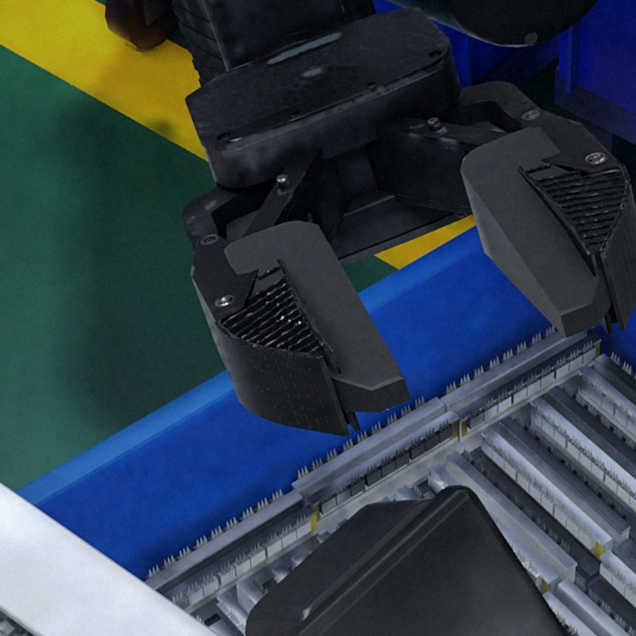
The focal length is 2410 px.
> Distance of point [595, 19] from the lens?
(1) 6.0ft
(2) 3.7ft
(1) 6.0ft
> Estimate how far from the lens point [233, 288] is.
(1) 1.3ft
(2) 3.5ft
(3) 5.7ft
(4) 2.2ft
(4) 2.2ft
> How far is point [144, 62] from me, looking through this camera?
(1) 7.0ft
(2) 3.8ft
(1) 7.0ft
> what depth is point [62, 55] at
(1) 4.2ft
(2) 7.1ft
(2) 7.1ft
